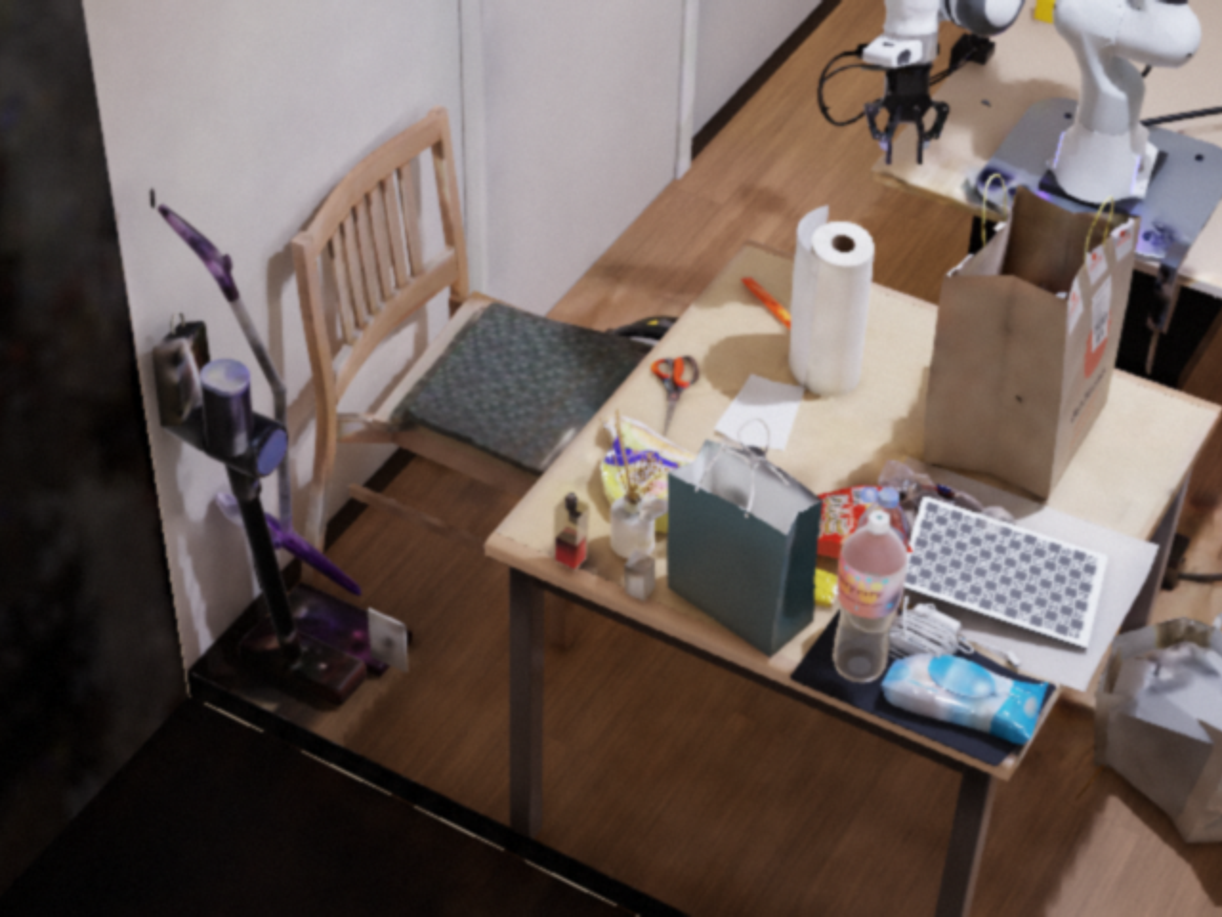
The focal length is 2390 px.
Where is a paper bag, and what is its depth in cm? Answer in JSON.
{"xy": [974, 350], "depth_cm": 376.1}
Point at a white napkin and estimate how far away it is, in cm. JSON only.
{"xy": [781, 405], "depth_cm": 402.2}
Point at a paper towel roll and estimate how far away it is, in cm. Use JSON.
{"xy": [814, 354], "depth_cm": 399.4}
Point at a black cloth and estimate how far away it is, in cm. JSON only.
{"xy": [862, 694], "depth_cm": 355.0}
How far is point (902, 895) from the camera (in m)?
4.217
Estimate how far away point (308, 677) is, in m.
4.541
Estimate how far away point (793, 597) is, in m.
3.596
